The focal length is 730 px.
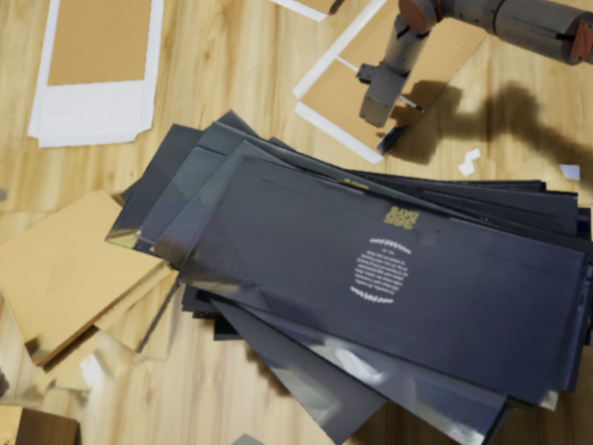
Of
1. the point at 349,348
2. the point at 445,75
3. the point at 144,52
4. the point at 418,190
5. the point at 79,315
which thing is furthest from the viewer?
the point at 144,52

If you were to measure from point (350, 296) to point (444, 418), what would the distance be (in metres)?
0.166

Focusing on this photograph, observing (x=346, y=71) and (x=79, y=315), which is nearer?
(x=79, y=315)

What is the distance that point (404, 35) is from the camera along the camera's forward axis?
979 mm

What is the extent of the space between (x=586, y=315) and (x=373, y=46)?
27.05 inches

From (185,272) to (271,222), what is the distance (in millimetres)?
120

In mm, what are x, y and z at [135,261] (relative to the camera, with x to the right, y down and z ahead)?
(-265, 65, 1209)

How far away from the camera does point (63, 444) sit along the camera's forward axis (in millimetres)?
1115

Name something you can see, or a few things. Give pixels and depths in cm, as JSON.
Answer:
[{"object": "finished cover", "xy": [437, 407], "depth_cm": 76.7}, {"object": "white sheet", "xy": [109, 40], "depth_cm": 142.1}]

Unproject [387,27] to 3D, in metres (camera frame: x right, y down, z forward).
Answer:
(0.167, -0.357, 1.345)

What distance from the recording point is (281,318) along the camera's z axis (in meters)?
0.823

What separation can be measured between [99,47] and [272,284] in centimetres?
79.1

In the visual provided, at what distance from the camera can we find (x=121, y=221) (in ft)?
3.072

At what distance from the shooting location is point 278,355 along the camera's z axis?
2.694 feet

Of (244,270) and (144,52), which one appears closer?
(244,270)

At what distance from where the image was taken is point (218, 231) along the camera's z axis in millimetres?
881

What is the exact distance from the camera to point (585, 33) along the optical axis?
0.768 meters

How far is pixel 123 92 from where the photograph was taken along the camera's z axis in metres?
1.376
